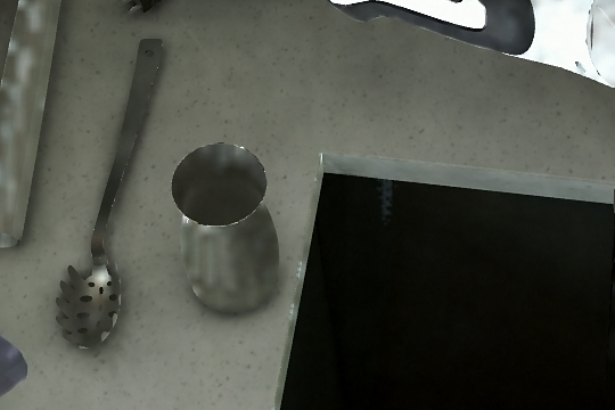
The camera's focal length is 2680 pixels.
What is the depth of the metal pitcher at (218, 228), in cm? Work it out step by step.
Real span: about 8.0 cm
Endpoints: (180, 235), (272, 219)
Span in pixels = sqrt((272 - 180)^2 + (235 - 219)^2) = 93 px
Depth = focal length * real span / span in pixels = 2680 * 8.0 / 93 = 230.5 cm
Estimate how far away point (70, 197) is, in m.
2.439
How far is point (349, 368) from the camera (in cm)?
284.3
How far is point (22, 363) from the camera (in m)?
1.718
